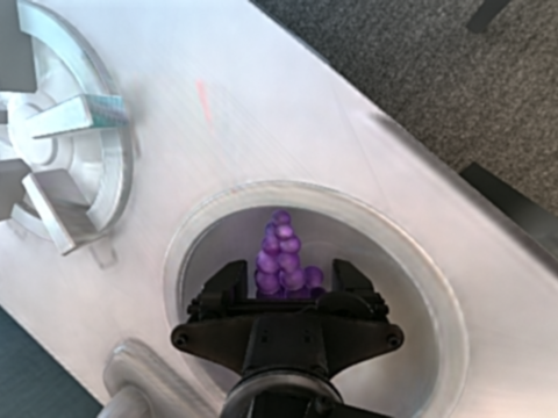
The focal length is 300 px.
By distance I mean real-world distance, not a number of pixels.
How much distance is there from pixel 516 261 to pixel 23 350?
0.361 meters

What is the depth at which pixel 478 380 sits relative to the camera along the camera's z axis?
0.125 m

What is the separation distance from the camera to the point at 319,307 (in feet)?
0.436

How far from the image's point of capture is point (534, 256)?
0.342 ft

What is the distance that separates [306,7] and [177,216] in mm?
561

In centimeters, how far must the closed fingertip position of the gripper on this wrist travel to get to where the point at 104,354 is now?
14.9

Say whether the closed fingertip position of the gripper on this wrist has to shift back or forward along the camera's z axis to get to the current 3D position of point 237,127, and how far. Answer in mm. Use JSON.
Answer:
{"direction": "back", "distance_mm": 61}

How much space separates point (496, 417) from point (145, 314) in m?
0.192

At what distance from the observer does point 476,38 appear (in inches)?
18.82

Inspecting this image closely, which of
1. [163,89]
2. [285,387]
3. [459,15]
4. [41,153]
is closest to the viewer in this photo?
[285,387]

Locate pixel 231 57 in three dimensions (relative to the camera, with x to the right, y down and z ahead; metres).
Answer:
(-0.019, -0.062, 0.126)

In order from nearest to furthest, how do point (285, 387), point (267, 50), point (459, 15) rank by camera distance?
point (285, 387), point (267, 50), point (459, 15)

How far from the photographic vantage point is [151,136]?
152mm

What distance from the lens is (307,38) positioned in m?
0.576

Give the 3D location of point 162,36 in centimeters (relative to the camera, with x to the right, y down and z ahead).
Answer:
(-5.1, -7.5, 13.5)

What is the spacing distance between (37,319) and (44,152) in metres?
0.146

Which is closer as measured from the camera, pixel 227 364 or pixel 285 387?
pixel 285 387

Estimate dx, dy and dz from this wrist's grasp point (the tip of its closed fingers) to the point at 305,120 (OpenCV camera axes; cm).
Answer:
(0.4, -7.8, -7.3)

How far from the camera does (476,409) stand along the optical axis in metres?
0.129

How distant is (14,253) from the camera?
0.749ft

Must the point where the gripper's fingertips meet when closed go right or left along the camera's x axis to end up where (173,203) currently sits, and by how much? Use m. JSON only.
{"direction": "left", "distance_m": 0.061}

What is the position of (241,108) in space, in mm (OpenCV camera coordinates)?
(-16, -43, 130)

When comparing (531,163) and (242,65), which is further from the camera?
(531,163)

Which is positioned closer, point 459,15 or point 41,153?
point 41,153

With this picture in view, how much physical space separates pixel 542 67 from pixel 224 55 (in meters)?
0.571

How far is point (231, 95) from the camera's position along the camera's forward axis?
13.0 centimetres

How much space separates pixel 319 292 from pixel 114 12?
0.182m
